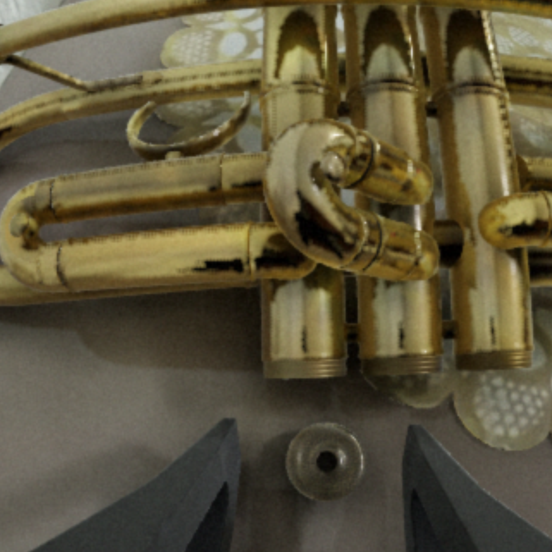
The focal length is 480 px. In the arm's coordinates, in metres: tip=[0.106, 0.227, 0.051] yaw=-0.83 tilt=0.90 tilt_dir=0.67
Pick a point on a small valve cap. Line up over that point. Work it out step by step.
Small valve cap: at (315, 444)
Spot straight below the gripper: (317, 448)
Offset right in the image ≈ 0.000 m
Offset up in the image ≈ 0.001 m
Image right, in the arm's axes = (cos(yaw), sin(yaw)) = (cos(-0.83), sin(-0.83)) = (0.675, -0.738)
Image up, in the arm's axes = (-sin(yaw), cos(yaw)) = (0.738, 0.675)
Move = offset right * image right + offset up * image up = 0.000 * (0.675, -0.738) + 0.001 * (0.738, 0.675) = (0.001, 0.001) m
New position = tip + move = (0.106, 0.227) + (0.001, 0.001) = (0.107, 0.228) m
Length of the move = sqrt(0.001^2 + 0.001^2) = 0.001 m
Lined up to begin with (within 0.02 m)? 0.001 < 0.02, so yes
